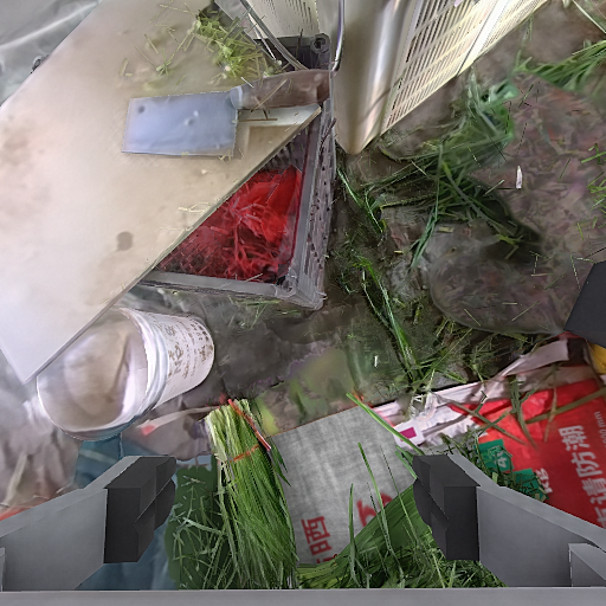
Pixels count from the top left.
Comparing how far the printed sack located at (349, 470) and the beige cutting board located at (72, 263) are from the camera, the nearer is the beige cutting board.
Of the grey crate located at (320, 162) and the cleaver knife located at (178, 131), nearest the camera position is the cleaver knife.
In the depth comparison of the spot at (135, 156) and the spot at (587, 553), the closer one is the spot at (587, 553).
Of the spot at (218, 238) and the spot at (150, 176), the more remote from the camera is the spot at (218, 238).
